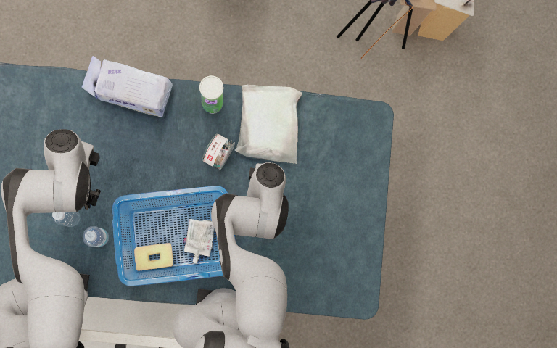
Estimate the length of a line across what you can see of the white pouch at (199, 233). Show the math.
True size ≈ 11.3 cm
Opposite edges: (196, 257), (202, 221)
Size in the image = √((202 − 196)² + (257 − 221)²) = 36 px
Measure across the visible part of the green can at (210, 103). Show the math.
True size ≈ 6.7 cm
Opposite edges: (201, 103), (223, 103)
Size in the image = 223 − 201 = 22 px
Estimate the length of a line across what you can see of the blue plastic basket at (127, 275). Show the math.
True size ≈ 26.6 cm
Opposite edges: (167, 190), (176, 281)
Size in the image = √((176 − 167)² + (281 − 190)²) = 91 px
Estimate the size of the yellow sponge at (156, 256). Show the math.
True size ≈ 11.3 cm
Opposite edges: (134, 259), (172, 254)
Size in the image = √((172 − 134)² + (259 − 254)²) = 38 px
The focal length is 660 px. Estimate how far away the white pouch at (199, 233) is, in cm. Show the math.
Distance from the camera = focal length × true size / size in the image = 660 × 11.3 / 36 = 207.2 cm
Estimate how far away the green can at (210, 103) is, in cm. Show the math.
Distance from the camera = focal length × true size / size in the image = 660 × 6.7 / 22 = 201.0 cm
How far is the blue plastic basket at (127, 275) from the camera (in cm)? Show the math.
Distance from the camera = focal length × true size / size in the image = 660 × 26.6 / 91 = 192.9 cm
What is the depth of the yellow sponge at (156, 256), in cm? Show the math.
Distance from the camera = focal length × true size / size in the image = 660 × 11.3 / 38 = 196.3 cm
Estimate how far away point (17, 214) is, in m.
1.39
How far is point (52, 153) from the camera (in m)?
1.42
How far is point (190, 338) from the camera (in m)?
1.59
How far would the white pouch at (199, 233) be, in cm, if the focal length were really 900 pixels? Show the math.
Distance from the camera = focal length × true size / size in the image = 900 × 11.3 / 36 = 282.5 cm
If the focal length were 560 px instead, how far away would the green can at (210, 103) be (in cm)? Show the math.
Distance from the camera = focal length × true size / size in the image = 560 × 6.7 / 22 = 170.5 cm
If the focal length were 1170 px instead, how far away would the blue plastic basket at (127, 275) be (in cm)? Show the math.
Distance from the camera = focal length × true size / size in the image = 1170 × 26.6 / 91 = 342.0 cm
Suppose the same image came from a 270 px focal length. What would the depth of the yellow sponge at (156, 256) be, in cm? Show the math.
Distance from the camera = focal length × true size / size in the image = 270 × 11.3 / 38 = 80.3 cm
